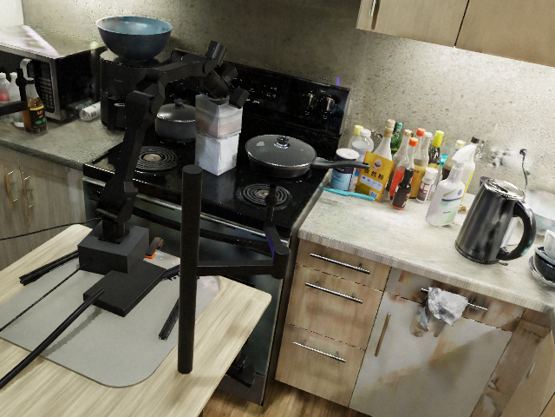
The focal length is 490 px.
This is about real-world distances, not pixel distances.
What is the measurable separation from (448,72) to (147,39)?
113.2 centimetres

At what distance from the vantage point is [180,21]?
204.9cm

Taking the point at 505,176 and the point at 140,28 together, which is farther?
the point at 140,28

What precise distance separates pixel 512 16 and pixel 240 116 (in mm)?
888

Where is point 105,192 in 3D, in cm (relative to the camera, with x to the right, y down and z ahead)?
(-45.6, -4.3, 128.9)

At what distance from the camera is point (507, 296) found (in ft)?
4.715

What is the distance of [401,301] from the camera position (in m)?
1.615

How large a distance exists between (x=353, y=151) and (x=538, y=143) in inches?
26.55

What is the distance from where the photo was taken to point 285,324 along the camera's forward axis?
1842 millimetres

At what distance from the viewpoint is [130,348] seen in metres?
1.125

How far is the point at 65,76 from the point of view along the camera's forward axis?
1.974m

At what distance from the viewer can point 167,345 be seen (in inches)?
45.24

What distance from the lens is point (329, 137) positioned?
1.923 metres

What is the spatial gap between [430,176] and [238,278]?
787 mm

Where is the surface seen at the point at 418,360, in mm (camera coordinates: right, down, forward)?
(494, 533, 1704)

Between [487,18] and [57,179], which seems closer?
[487,18]

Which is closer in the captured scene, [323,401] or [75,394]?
[75,394]
